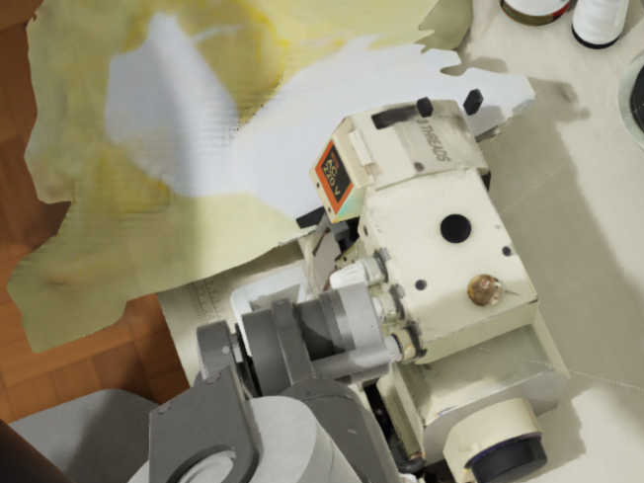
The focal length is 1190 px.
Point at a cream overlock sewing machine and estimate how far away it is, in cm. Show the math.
Pixel: (431, 148)
Edge pixels: (390, 103), (490, 452)
Size in the image = √((490 − 390)² + (452 − 103)²) = 363 px
True size ≈ 28.3 cm
Depth = focal length × true size ÷ size in the image = 1190 × 28.3 ÷ 363 = 92.8 cm
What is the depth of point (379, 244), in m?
0.903
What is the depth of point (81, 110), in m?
1.139
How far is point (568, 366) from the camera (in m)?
1.057
